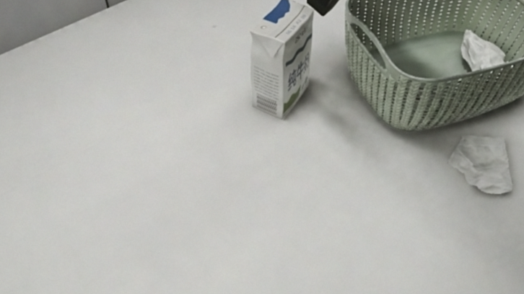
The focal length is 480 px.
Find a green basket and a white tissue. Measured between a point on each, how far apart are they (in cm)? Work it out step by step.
Green basket: pixel (437, 72), depth ≈ 56.4 cm
White tissue: pixel (490, 154), depth ≈ 47.6 cm
Difference in the image plane ≈ 8.8 cm
Depth difference = 56.4 - 47.6 = 8.8 cm
Straight-line distance = √(difference in the image plane² + depth difference²) = √(8.8² + 8.8²) = 12.4 cm
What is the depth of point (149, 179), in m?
0.465
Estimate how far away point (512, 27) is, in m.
0.555
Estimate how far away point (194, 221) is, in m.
0.434
